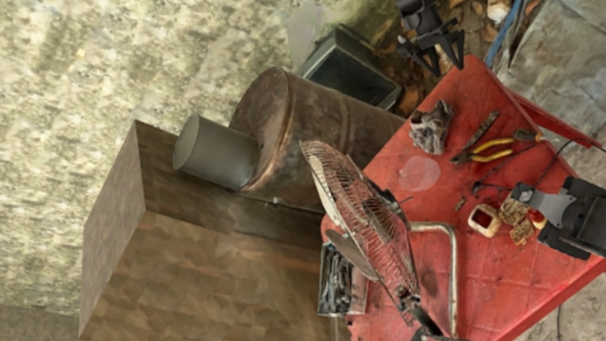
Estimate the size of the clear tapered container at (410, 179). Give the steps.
Physical span ≈ 10.5 cm
Edge pixels: (400, 173), (440, 173)
Span in the image = 440 - 400 = 40 px
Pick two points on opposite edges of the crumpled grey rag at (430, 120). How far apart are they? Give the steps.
Physical span ≈ 11.9 cm
Edge pixels: (423, 148), (435, 104)
Span in the image = √((435 - 423)² + (148 - 104)²) = 46 px
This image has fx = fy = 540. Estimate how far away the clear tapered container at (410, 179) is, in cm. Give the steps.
Depth = focal length × physical span / span in the image = 540 × 10.5 / 40 = 141.8 cm
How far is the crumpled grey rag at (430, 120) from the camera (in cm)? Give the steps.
Depth = focal length × physical span / span in the image = 540 × 11.9 / 46 = 139.7 cm
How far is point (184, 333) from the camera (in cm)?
208.5
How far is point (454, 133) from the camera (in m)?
1.360
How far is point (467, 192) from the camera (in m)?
1.263
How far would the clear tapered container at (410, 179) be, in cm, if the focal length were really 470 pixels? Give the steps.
Depth = focal length × physical span / span in the image = 470 × 10.5 / 40 = 123.4 cm
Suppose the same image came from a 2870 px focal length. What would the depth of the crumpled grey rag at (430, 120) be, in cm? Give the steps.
Depth = focal length × physical span / span in the image = 2870 × 11.9 / 46 = 742.5 cm
